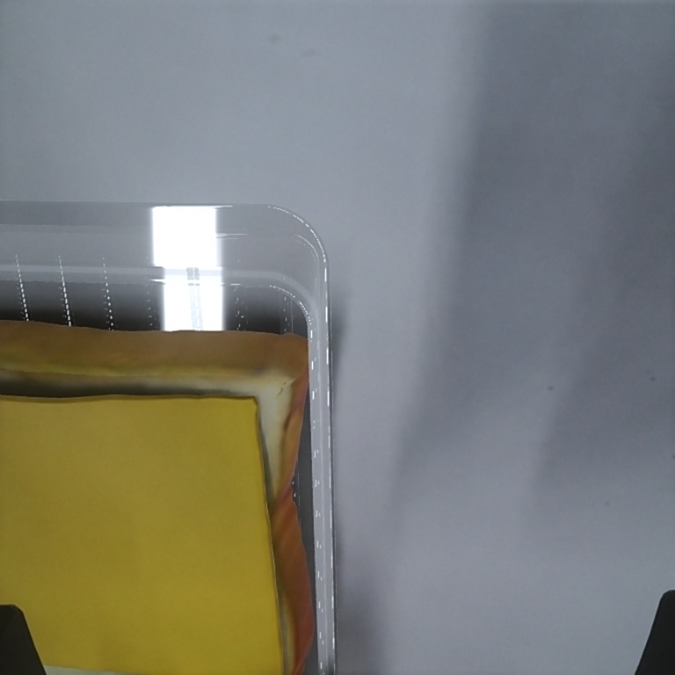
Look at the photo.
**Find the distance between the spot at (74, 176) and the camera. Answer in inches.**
7 in

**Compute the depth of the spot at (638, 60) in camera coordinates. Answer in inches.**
6 in

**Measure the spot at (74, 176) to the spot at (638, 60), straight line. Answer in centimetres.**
13 cm

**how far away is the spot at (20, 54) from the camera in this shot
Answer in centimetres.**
17 cm

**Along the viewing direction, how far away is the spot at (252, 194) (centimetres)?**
18 cm

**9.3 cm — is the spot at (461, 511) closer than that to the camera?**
no

